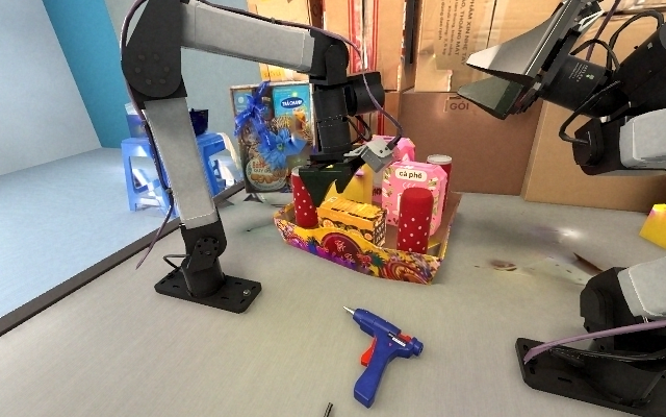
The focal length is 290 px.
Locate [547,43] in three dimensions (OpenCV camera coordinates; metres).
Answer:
(0.248, -0.191, 0.339)

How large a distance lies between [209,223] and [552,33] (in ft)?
1.726

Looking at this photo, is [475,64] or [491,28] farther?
[491,28]

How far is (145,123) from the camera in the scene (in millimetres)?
403

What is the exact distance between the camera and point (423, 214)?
501 mm

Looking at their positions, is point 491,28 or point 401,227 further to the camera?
point 491,28

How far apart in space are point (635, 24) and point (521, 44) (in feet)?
1.657

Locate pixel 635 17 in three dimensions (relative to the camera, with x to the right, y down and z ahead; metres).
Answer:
(0.354, -0.223, 0.343)

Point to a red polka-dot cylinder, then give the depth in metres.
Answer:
[414, 227], 0.514 metres

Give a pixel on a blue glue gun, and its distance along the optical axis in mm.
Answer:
(370,322), 450 mm

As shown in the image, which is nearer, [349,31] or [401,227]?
[401,227]

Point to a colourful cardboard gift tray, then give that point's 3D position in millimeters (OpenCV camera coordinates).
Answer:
(343, 250), at (22, 83, 578)

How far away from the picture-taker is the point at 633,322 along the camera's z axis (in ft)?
0.990

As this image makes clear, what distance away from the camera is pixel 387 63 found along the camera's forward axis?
0.788m

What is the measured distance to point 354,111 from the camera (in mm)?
531

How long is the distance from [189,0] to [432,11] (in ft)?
2.006

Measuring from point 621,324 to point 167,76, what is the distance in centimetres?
59.5

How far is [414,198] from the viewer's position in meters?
0.494

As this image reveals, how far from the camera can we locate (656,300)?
11.09 inches

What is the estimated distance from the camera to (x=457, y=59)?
76.3 cm
